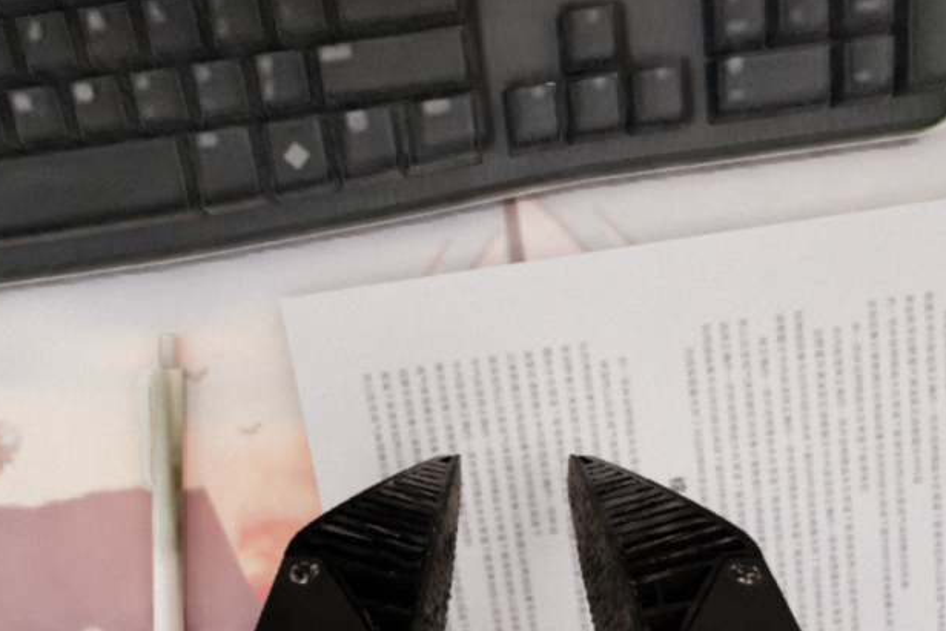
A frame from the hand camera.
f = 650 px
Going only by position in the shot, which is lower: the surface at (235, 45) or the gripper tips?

the gripper tips

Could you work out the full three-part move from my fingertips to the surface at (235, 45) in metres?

left: 0.083 meters, up: 0.099 meters, forward: 0.080 meters

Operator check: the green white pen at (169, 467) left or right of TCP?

left

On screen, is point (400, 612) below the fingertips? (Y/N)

Y

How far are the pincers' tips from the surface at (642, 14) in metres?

0.145 meters

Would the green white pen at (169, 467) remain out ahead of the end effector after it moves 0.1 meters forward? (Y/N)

N

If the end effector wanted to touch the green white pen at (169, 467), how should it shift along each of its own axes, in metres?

left: 0.121 meters, down: 0.038 meters, forward: 0.059 meters

